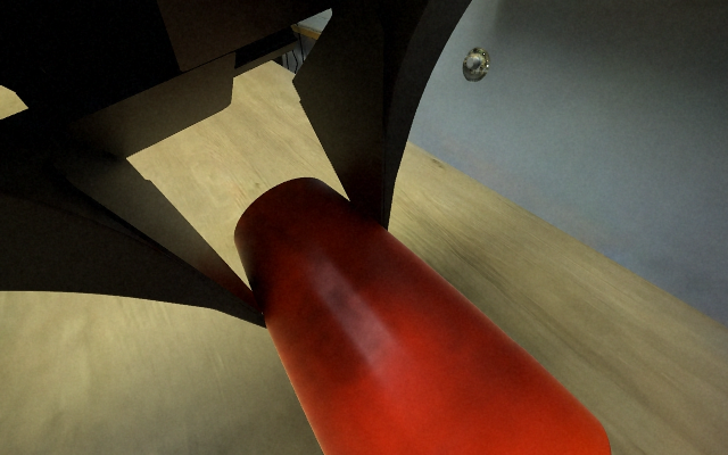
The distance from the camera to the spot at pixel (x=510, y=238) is 33.0 cm.
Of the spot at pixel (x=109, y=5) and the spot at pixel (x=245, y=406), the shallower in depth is the spot at pixel (x=109, y=5).
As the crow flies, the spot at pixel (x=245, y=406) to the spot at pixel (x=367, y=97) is 18.5 cm.
